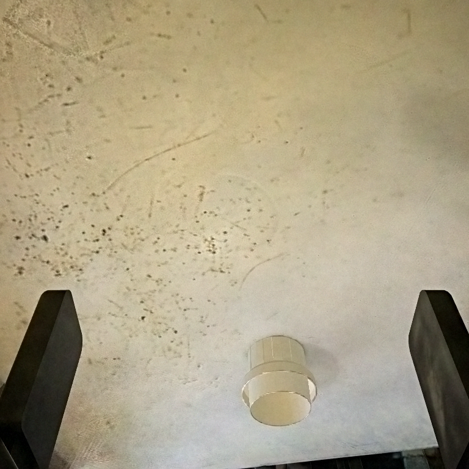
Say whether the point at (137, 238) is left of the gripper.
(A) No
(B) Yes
B
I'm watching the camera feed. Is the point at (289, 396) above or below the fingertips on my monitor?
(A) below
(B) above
A
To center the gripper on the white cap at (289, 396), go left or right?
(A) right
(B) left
A
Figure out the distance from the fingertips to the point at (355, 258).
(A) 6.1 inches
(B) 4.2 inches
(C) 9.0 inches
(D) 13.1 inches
D
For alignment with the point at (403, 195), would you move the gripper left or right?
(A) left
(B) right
B
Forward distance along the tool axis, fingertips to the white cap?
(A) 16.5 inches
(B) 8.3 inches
B
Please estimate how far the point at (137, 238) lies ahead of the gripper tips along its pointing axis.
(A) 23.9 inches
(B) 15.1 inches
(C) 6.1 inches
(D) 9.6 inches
D
